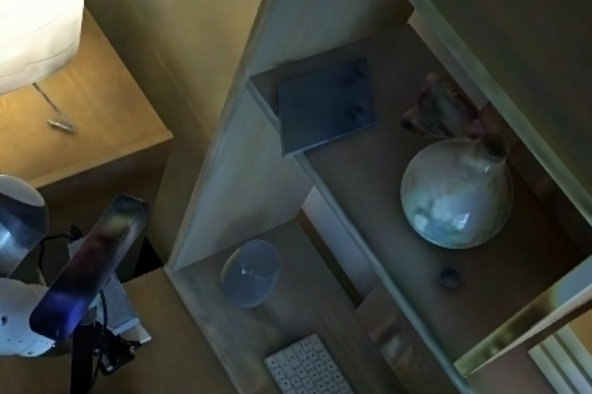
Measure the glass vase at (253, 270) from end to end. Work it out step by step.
Real span ≈ 10.8 cm
Edge pixels: (226, 298), (276, 248)
Span in the image = √((276 − 226)² + (298 − 248)²) = 71 px
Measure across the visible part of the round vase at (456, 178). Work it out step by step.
Real span ≈ 15.9 cm
Edge pixels: (453, 86), (459, 248)
Span in the image = √((459 − 453)² + (248 − 86)²) = 162 px
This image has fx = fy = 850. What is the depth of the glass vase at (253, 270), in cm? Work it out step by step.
Depth = focal length × real span ÷ span in the image = 850 × 10.8 ÷ 71 = 129.3 cm
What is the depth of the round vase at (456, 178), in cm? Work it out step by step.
Depth = focal length × real span ÷ span in the image = 850 × 15.9 ÷ 162 = 83.4 cm
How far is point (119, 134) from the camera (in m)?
1.51
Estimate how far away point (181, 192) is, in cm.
187.1
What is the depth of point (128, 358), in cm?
116.5
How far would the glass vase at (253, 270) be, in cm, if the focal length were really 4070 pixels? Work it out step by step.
Depth = focal length × real span ÷ span in the image = 4070 × 10.8 ÷ 71 = 619.1 cm
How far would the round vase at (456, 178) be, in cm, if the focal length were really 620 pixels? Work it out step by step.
Depth = focal length × real span ÷ span in the image = 620 × 15.9 ÷ 162 = 60.9 cm
